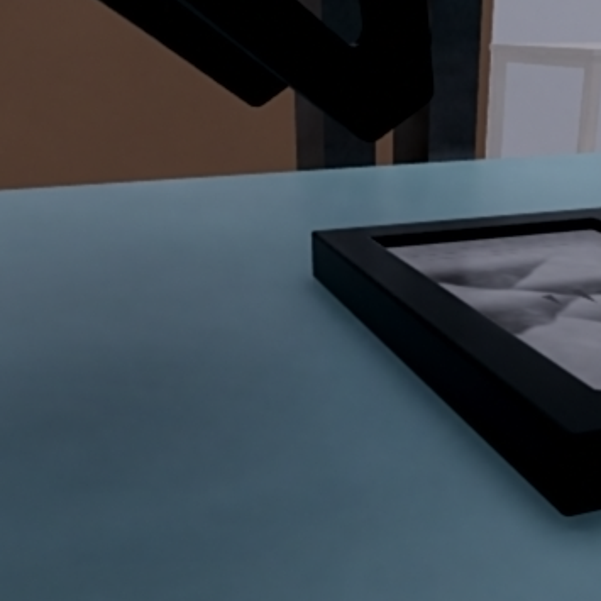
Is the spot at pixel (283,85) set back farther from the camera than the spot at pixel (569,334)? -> yes
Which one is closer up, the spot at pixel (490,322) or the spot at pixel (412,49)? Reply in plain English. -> The spot at pixel (412,49) is in front.
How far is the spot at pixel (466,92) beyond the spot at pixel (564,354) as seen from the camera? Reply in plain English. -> It's 52.8 cm deeper.
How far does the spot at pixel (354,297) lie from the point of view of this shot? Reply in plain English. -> 23.0 cm, roughly.
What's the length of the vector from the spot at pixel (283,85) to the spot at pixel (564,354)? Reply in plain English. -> 9.9 cm or so.
